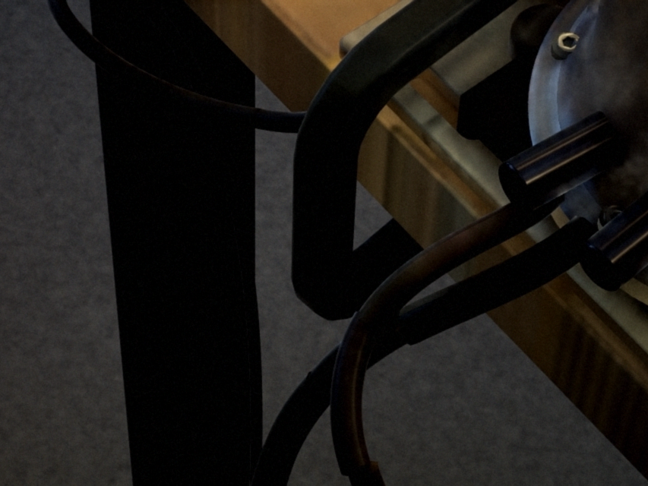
- Pixel (82,118) and pixel (204,115): which of them is farther from the lens?
A: pixel (204,115)
B: pixel (82,118)
- B
- Compare the depth of pixel (161,339) and pixel (42,66); which is closer to the camera?
A: pixel (42,66)
B: pixel (161,339)
- B
- how far away is pixel (322,179) from the camera in this shot
A: 1339 millimeters
B: 2735 millimeters
C: 656 millimeters
- C
- From where this photo was taken, how far away is pixel (555,276)?
A: 378 millimeters
B: 1035 millimeters
C: 625 millimeters
- C
- Camera distance of pixel (609,257)?
A: 1273 millimeters
B: 605 millimeters
C: 2680 millimeters
- B
